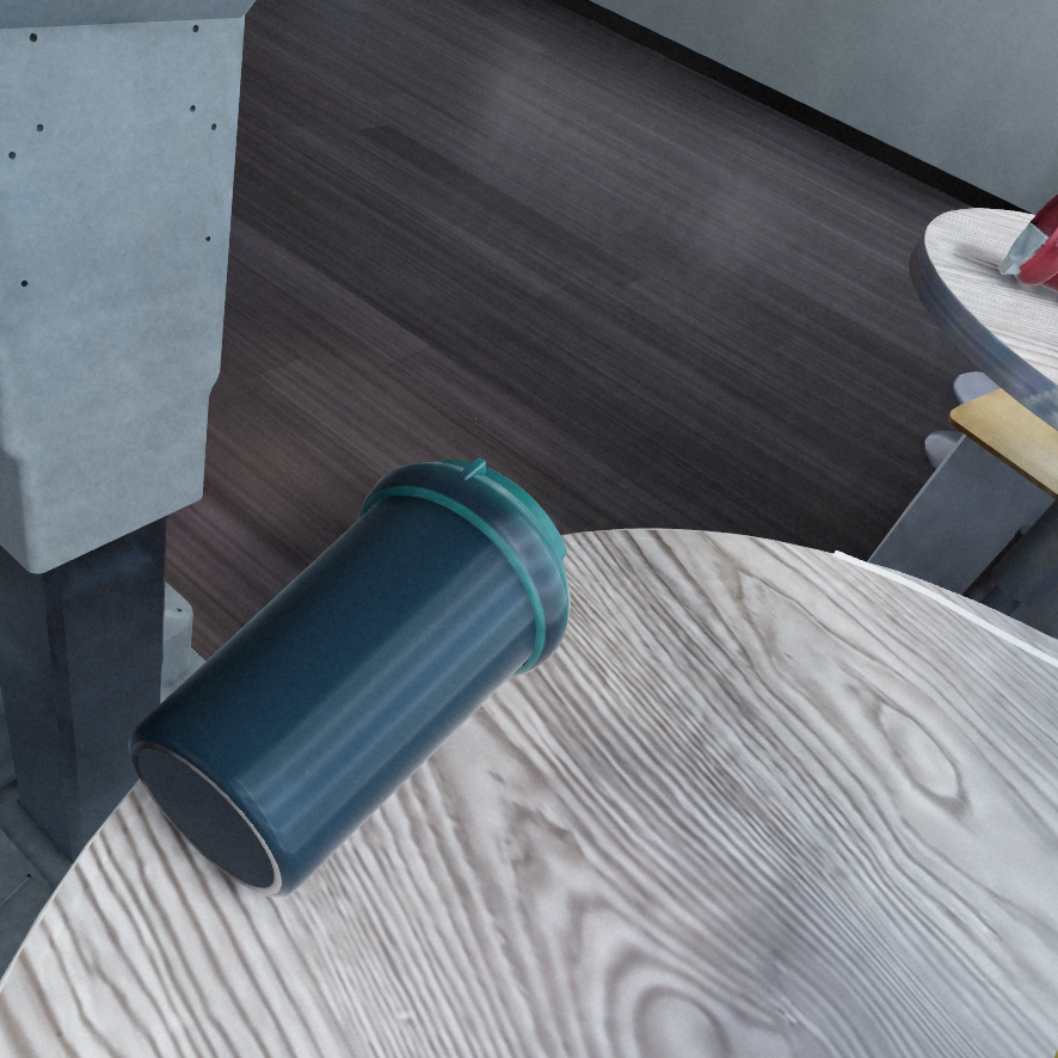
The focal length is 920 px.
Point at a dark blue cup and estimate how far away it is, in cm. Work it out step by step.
Pixel: (387, 683)
Edges: (189, 843), (533, 499)
Size in the image = sqrt((533 - 189)**2 + (843 - 499)**2) = 486 px
Real size ~ 14.7 cm
Distance = focal length * real size / size in the image = 920 * 14.7 / 486 = 27.8 cm
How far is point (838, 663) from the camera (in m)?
0.415
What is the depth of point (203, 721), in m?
0.241
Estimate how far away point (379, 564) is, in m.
0.280
